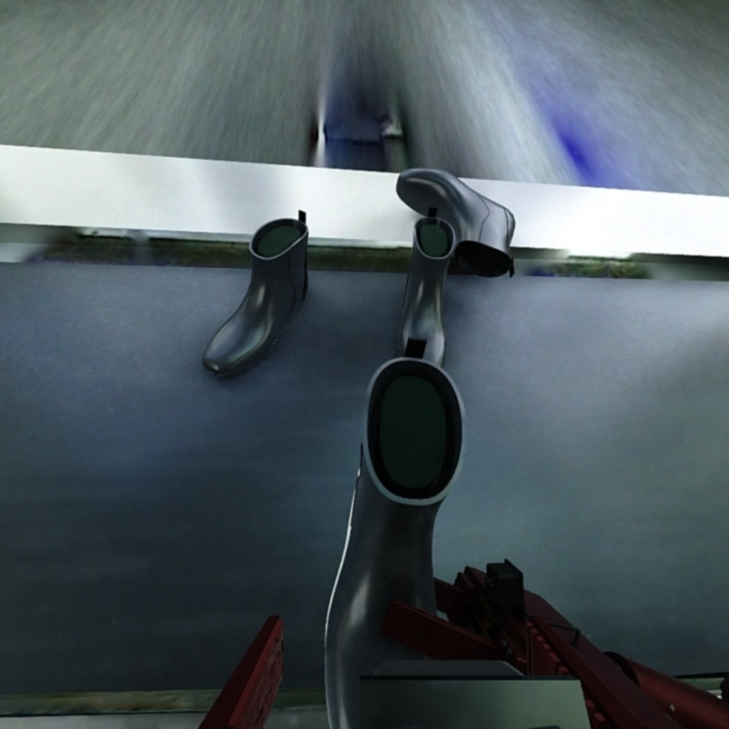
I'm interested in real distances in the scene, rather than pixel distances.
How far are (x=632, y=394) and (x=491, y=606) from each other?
49.8cm

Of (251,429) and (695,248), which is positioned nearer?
(251,429)

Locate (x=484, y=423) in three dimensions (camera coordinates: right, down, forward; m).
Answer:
(0.195, 0.100, 0.502)

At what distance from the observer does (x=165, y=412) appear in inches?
19.47

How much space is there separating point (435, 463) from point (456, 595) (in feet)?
0.514

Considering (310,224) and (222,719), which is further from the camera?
(310,224)

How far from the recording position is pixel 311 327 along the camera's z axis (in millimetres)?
593

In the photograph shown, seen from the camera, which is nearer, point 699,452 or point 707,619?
point 707,619

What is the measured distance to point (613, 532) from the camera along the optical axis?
0.416 metres

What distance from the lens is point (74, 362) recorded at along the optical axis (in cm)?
53.7

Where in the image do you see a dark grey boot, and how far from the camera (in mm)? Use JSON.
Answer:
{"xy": [275, 285], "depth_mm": 528}

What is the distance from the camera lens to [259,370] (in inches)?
21.30

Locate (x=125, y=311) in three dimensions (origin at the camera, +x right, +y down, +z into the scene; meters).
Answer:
(-0.415, -0.083, 0.597)

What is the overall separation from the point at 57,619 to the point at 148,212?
66.4 centimetres

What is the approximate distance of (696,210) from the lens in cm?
76.6

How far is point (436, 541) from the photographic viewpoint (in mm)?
404

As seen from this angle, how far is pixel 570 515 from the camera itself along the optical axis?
427 mm

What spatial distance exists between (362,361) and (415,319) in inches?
4.45
